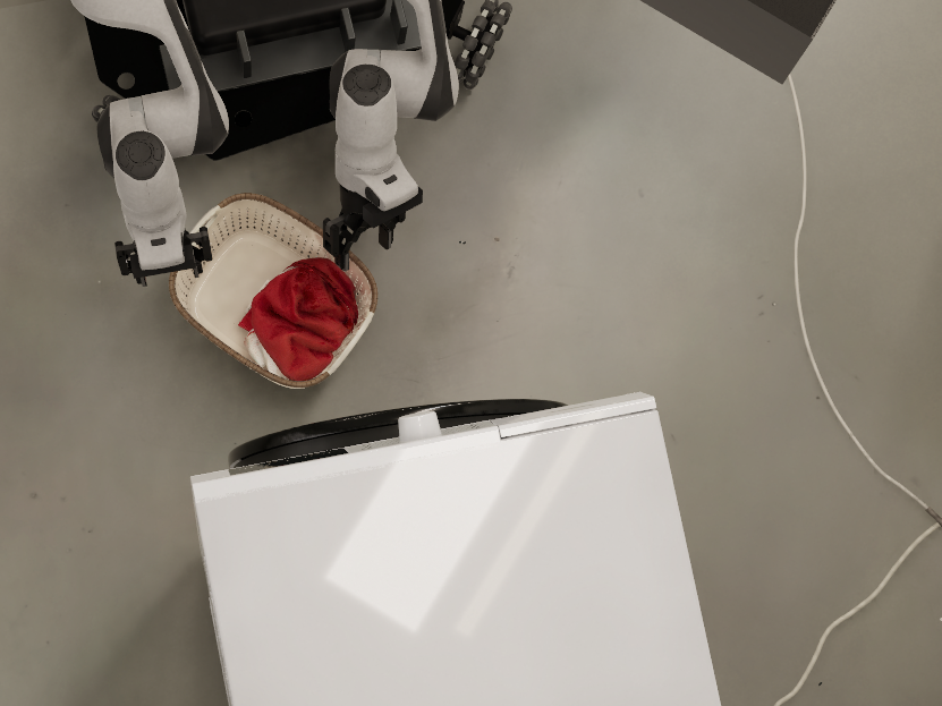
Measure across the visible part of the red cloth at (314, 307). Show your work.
Physical span ≈ 17.8 cm
Opposite edges: (268, 354), (347, 275)
Apparent span = √((347 − 268)² + (354 − 275)²) = 112 px
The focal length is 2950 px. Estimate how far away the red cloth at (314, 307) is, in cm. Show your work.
Depth = focal length × physical span ÷ apparent span = 2950 × 17.8 ÷ 112 = 468.8 cm
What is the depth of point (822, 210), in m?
4.658
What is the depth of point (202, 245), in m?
4.300
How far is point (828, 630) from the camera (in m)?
4.540
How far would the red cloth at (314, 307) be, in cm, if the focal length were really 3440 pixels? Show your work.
Depth = focal length × physical span ÷ apparent span = 3440 × 17.8 ÷ 112 = 546.7 cm
